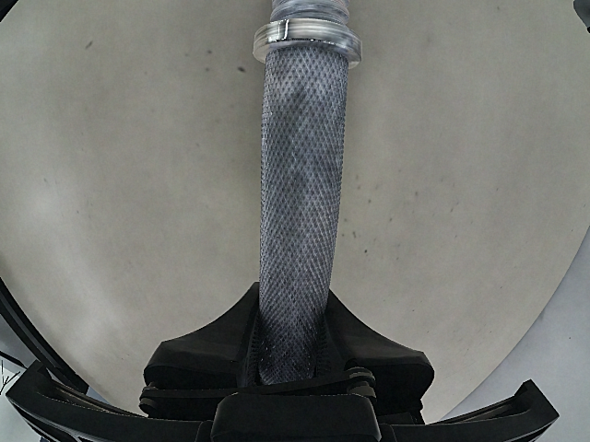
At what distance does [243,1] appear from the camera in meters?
0.091

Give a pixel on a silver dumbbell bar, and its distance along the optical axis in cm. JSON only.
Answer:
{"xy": [290, 193], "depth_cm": 7.1}

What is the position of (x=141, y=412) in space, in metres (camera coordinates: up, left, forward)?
(-0.334, 0.268, 0.324)

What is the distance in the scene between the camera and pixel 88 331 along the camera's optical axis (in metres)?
0.201

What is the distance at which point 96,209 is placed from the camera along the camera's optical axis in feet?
0.449

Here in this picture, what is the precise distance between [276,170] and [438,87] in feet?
0.355

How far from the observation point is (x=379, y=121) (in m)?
0.124

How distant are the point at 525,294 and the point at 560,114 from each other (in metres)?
0.205

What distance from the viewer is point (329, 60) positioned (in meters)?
0.061

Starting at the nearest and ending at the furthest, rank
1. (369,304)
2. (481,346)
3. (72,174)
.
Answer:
(72,174)
(369,304)
(481,346)

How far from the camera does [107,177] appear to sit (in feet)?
0.419

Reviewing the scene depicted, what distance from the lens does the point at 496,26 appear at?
0.304 ft

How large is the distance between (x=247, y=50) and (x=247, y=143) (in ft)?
0.151

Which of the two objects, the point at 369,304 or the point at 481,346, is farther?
the point at 481,346

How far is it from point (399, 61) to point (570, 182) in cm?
20.8

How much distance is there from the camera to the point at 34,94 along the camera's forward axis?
94mm

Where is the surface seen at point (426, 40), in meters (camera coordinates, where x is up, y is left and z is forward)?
(0.092, -0.067, 0.102)
